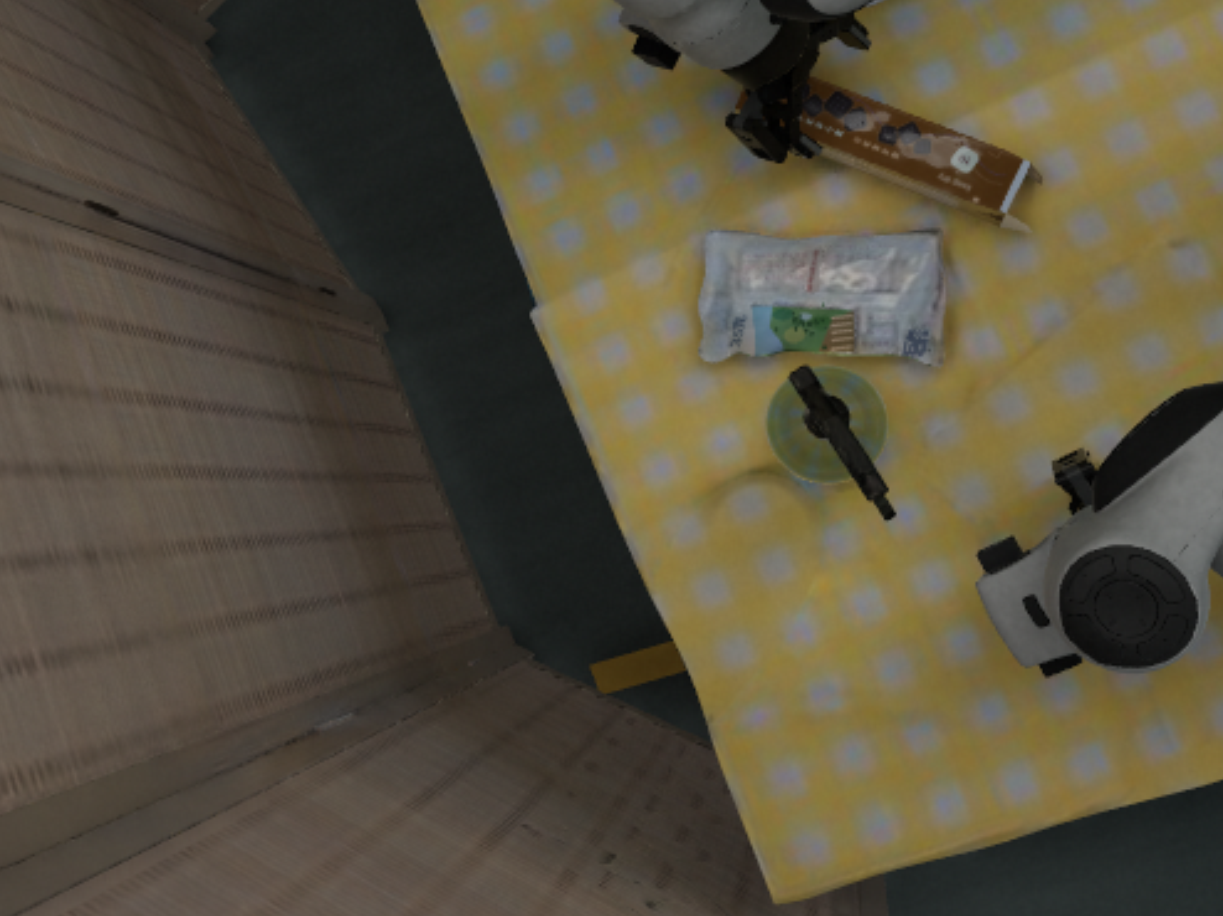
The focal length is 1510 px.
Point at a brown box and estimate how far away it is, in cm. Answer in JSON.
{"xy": [927, 162], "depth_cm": 122.0}
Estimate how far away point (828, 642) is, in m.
1.255
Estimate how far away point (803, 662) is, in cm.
125.9
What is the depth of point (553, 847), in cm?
128.7
